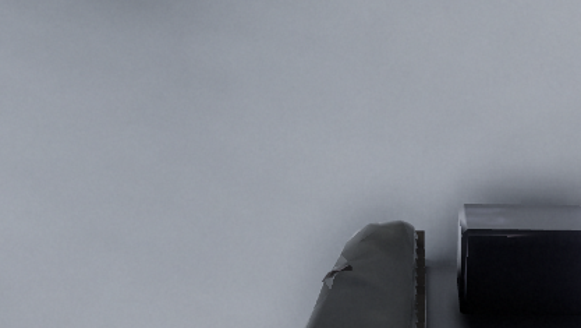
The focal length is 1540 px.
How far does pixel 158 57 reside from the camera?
0.104 metres

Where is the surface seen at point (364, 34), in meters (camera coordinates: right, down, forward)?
(0.005, -0.009, 0.103)

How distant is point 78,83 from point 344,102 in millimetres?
18

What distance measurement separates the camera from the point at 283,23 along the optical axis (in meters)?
0.102

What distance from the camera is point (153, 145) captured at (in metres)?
0.109

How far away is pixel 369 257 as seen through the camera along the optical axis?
0.099 metres

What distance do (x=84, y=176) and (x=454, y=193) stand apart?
26 mm

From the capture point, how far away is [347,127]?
10.7cm

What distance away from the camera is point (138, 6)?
10.2 centimetres

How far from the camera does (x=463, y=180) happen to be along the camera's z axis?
0.110 m

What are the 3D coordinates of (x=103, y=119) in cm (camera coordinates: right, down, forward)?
(-1.3, -0.3, 10.8)

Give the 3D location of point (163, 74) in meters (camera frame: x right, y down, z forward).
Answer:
(-0.009, -0.006, 0.105)

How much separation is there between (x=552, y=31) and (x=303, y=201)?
2.2 cm

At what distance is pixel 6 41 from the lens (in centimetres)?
10.4

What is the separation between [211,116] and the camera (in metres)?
0.107
